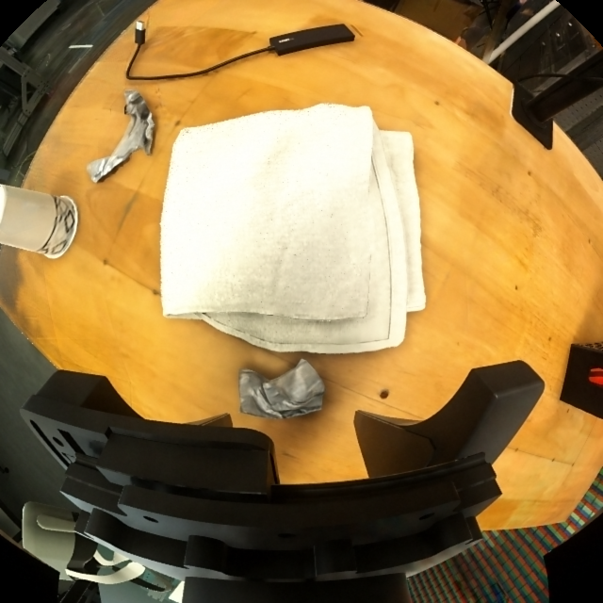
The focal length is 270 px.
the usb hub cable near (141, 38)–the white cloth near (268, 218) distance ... 31 centimetres
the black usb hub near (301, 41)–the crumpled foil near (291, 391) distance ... 35 centimetres
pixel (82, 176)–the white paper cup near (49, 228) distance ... 7 centimetres
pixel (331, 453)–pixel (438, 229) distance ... 23 centimetres
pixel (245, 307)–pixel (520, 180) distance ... 32 centimetres
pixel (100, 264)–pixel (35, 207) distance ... 9 centimetres
